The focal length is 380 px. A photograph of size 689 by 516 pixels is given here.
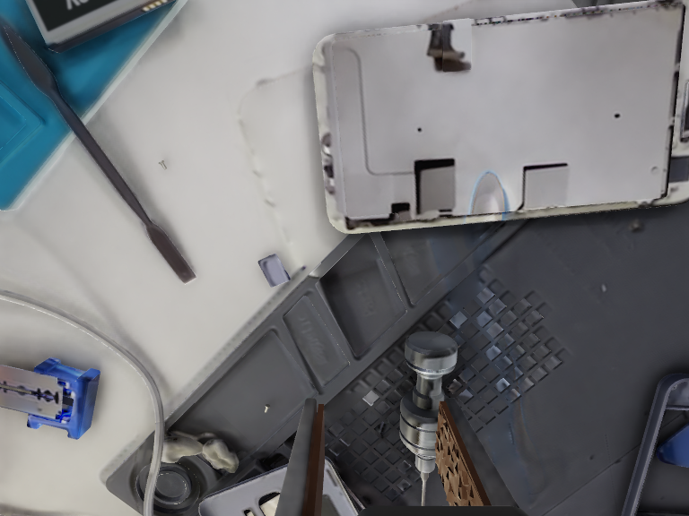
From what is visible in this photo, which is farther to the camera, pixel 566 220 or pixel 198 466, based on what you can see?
pixel 198 466

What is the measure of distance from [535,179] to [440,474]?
11.9cm

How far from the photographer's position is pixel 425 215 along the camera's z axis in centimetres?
16.0

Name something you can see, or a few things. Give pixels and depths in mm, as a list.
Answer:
- razor blade [20,398]: 180 mm
- dark metal spudger [48,88]: 151 mm
- silver phone screen assembly [559,150]: 154 mm
- white cable [157,416]: 184 mm

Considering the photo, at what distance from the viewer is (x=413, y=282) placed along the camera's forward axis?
0.573ft

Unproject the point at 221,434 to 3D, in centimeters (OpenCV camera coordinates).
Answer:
(-6.3, 9.0, 19.4)

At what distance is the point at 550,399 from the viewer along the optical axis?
18.8 cm

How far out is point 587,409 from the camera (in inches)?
7.42

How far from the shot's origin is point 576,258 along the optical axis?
17.1cm

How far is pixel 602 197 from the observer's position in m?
0.16

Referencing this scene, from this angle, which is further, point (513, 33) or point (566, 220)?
point (566, 220)

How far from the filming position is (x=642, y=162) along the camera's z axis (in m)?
0.15

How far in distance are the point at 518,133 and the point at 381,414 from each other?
14.4cm

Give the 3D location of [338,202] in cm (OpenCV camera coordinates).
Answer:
(-0.2, -2.3, 16.1)

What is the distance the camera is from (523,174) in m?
0.16

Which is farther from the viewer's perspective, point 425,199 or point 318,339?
point 318,339

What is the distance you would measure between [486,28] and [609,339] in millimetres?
149

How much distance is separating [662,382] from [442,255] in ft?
0.40
